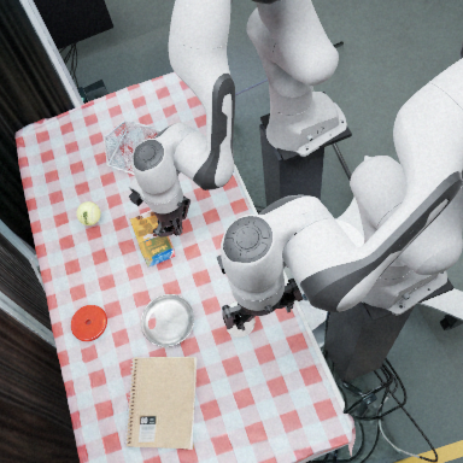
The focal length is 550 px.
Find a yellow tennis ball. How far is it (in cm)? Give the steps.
Pixel: (92, 212)
Edge pixels: (80, 205), (96, 221)
Apparent size = √((96 − 80)² + (221 − 205)²) = 23 px
Real size ≈ 6.4 cm
Distance from the camera = focal length × real size ÷ apparent size = 550 × 6.4 ÷ 23 = 153.0 cm
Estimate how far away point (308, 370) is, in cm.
126.0
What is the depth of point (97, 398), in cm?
131.5
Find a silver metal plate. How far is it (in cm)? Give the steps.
Pixel: (166, 315)
Edge pixels: (141, 320), (194, 320)
Apparent size = 194 − 141 = 53 px
Real size ≈ 13.4 cm
Distance from the camera = focal length × real size ÷ apparent size = 550 × 13.4 ÷ 53 = 139.1 cm
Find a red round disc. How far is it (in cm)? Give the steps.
Pixel: (82, 332)
Edge pixels: (71, 323), (107, 323)
Apparent size = 107 − 71 = 36 px
Real size ≈ 9.6 cm
Distance from the camera = focal length × real size ÷ apparent size = 550 × 9.6 ÷ 36 = 146.7 cm
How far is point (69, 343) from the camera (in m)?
1.400
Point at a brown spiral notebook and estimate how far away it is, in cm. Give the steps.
Pixel: (171, 391)
Edge pixels: (159, 447), (162, 357)
Apparent size = √((162 − 159)² + (447 − 357)²) = 90 px
Real size ≈ 20.3 cm
Distance from the camera = focal length × real size ÷ apparent size = 550 × 20.3 ÷ 90 = 124.1 cm
